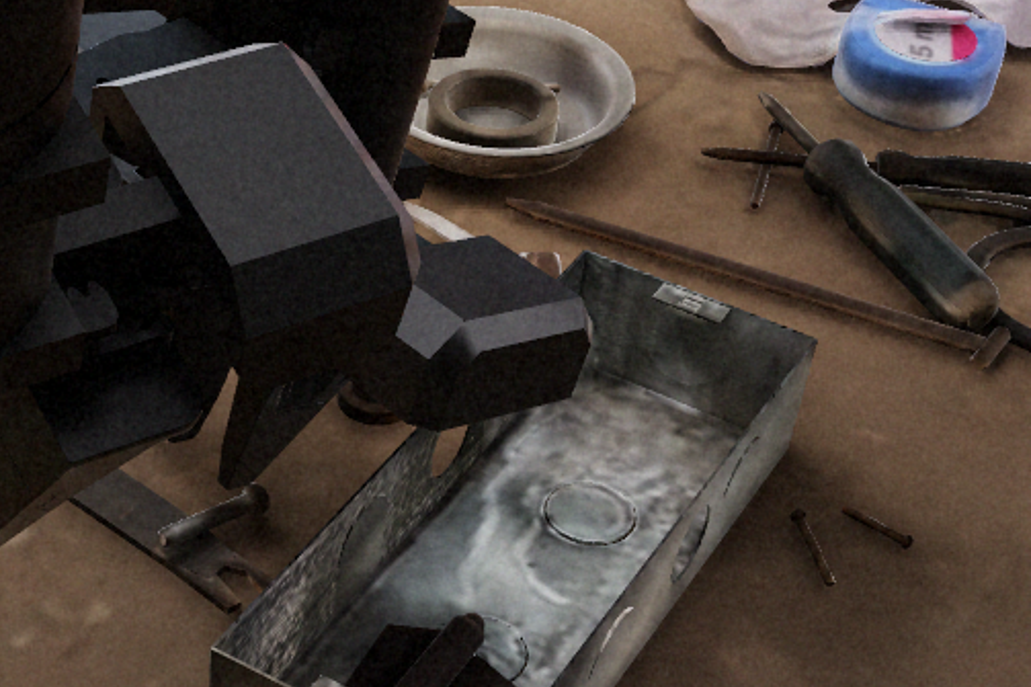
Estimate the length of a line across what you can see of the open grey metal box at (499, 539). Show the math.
Real size ~ 9.1 cm
Endpoints: (387, 457), (644, 645)
Size in the image = sqrt((644 - 387)**2 + (645 - 457)**2) = 318 px
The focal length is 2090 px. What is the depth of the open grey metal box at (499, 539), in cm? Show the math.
Depth = focal length * real size / size in the image = 2090 * 9.1 / 318 = 59.8 cm
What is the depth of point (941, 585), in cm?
62.7
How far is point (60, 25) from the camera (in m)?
0.280
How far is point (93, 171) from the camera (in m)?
0.301
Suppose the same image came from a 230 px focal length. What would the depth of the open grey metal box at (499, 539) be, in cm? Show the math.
Depth = focal length * real size / size in the image = 230 * 9.1 / 318 = 6.6 cm
